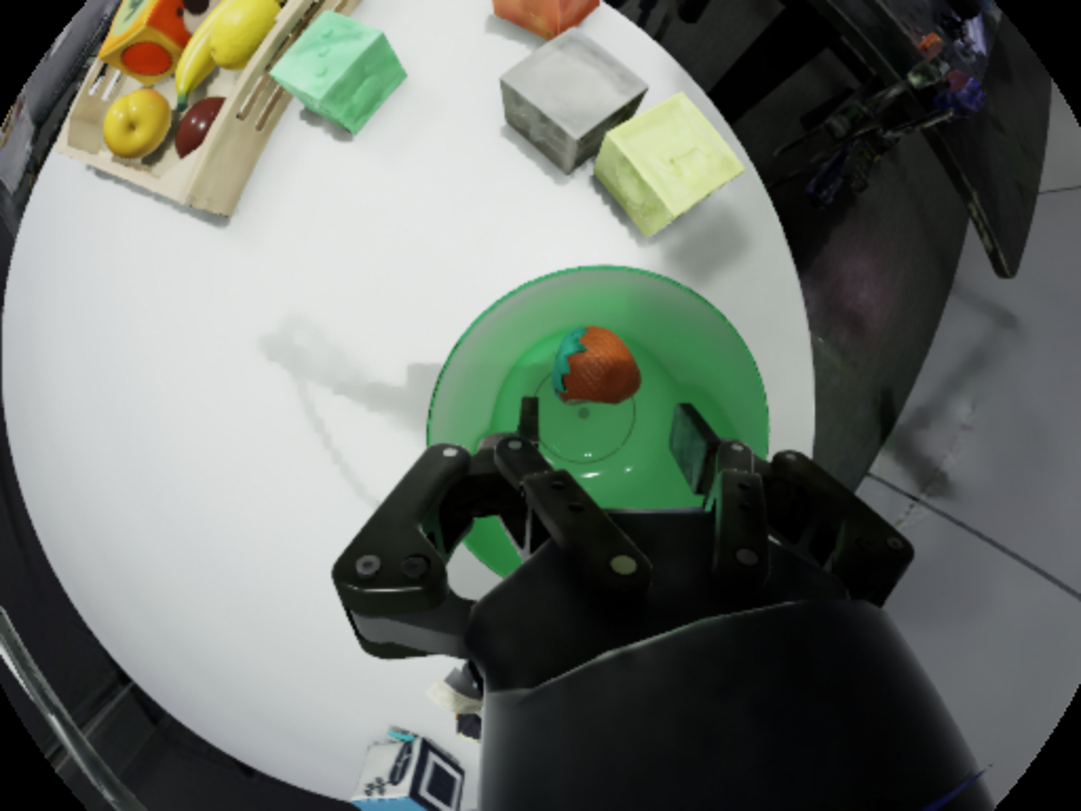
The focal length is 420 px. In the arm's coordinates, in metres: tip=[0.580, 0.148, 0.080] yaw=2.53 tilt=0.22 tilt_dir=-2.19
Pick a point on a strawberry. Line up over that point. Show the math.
Strawberry: pixel (594, 374)
Going straight down, the gripper lands at: (590, 396)
Offset right in the image ≈ -0.001 m
Offset up in the image ≈ 0.013 m
Image right, in the arm's axes = (cos(yaw), sin(yaw)) = (cos(2.53), sin(2.53)) = (-0.819, 0.574)
Image up, in the arm's axes = (-sin(yaw), cos(yaw)) = (-0.574, -0.819)
Move = offset right × image right + offset up × image up = -0.001 × (-0.819, 0.574) + 0.013 × (-0.574, -0.819) = (-0.007, -0.011) m
Goal = tip + move = (0.580, 0.148) + (-0.007, -0.011) = (0.573, 0.137) m
Length of the move = √((-0.007)² + (-0.011)²) = 0.013 m
Lined up before the move (within 0.02 m)? 0.013 < 0.02, so yes
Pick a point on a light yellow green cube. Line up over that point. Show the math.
Light yellow green cube: pixel (668, 174)
Going straight down, the gripper lands at: (590, 396)
Offset right in the image ≈ 0.032 m
Offset up in the image ≈ 0.115 m
Image right, in the arm's axes = (cos(yaw), sin(yaw)) = (cos(2.53), sin(2.53)) = (-0.819, 0.574)
Image up, in the arm's axes = (-sin(yaw), cos(yaw)) = (-0.574, -0.819)
Move = offset right × image right + offset up × image up = 0.032 × (-0.819, 0.574) + 0.115 × (-0.574, -0.819) = (-0.092, -0.076) m
Goal = tip + move = (0.580, 0.148) + (-0.092, -0.076) = (0.488, 0.072) m
Length of the move = √((-0.092)² + (-0.076)²) = 0.119 m
Lined up before the move (within 0.02 m)? 0.119 ≥ 0.02, so no
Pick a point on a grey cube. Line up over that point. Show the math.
Grey cube: pixel (575, 93)
Going straight down, the gripper lands at: (590, 396)
Offset right in the image ≈ -0.014 m
Offset up in the image ≈ 0.155 m
Image right, in the arm's axes = (cos(yaw), sin(yaw)) = (cos(2.53), sin(2.53)) = (-0.819, 0.574)
Image up, in the arm's axes = (-sin(yaw), cos(yaw)) = (-0.574, -0.819)
Move = offset right × image right + offset up × image up = -0.014 × (-0.819, 0.574) + 0.155 × (-0.574, -0.819) = (-0.078, -0.135) m
Goal = tip + move = (0.580, 0.148) + (-0.078, -0.135) = (0.502, 0.013) m
Length of the move = √((-0.078)² + (-0.135)²) = 0.156 m
Lined up before the move (within 0.02 m)? 0.156 ≥ 0.02, so no
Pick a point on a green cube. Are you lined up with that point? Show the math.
Green cube: pixel (334, 66)
Going straight down, the gripper lands at: (590, 396)
Offset right in the image ≈ -0.148 m
Offset up in the image ≈ 0.186 m
Image right, in the arm's axes = (cos(yaw), sin(yaw)) = (cos(2.53), sin(2.53)) = (-0.819, 0.574)
Image up, in the arm's axes = (-sin(yaw), cos(yaw)) = (-0.574, -0.819)
Move = offset right × image right + offset up × image up = -0.148 × (-0.819, 0.574) + 0.186 × (-0.574, -0.819) = (0.014, -0.237) m
Goal = tip + move = (0.580, 0.148) + (0.014, -0.237) = (0.594, -0.089) m
Length of the move = √(0.014² + (-0.237)²) = 0.237 m
Lined up (within 0.02 m)? 0.237 ≥ 0.02, so no
